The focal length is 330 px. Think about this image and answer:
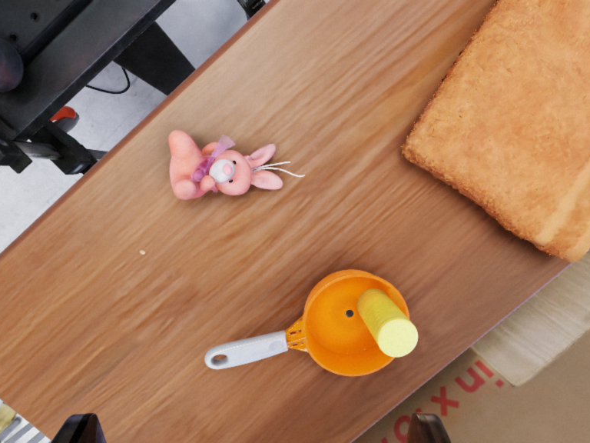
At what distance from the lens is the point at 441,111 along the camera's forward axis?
10.03 inches

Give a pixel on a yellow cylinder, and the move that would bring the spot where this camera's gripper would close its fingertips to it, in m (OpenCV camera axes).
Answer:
(401,343), offset (0.086, 0.032, 0.130)

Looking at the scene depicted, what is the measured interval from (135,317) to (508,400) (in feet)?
1.092

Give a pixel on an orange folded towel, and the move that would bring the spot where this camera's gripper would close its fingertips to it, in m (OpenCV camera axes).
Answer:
(569, 74), offset (0.225, -0.169, 0.154)

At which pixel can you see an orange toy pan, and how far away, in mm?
[314, 333], 294 mm

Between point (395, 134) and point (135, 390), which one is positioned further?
point (135, 390)

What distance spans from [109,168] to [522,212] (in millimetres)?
334

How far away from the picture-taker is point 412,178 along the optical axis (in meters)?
0.283

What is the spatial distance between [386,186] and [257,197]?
11.0 centimetres

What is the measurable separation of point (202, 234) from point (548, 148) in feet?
0.943

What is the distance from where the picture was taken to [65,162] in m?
0.352

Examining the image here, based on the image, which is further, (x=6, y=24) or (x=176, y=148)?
(x=6, y=24)

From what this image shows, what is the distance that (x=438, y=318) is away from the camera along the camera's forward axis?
12.03 inches

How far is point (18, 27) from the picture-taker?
0.903ft

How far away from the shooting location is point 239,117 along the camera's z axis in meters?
0.265

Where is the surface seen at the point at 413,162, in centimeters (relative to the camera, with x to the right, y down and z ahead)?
(9.8, -4.9, 27.3)

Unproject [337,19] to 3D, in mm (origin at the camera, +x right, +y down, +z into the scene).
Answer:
(33, -158, 258)

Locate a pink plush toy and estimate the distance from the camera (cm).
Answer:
[213,174], 23.8 cm

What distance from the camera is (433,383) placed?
1.121 ft

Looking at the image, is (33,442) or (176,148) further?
(33,442)

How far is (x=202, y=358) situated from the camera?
29.7 centimetres
